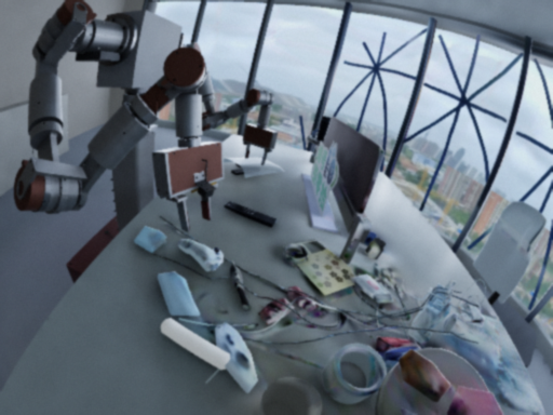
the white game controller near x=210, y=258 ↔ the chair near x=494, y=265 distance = 1474 millimetres
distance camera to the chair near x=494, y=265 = 945 millimetres
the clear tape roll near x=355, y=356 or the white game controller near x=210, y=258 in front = the clear tape roll
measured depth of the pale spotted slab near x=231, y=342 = 345 millimetres
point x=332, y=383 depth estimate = 303 millimetres
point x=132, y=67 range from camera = 559 millimetres
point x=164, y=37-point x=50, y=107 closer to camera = point x=50, y=107
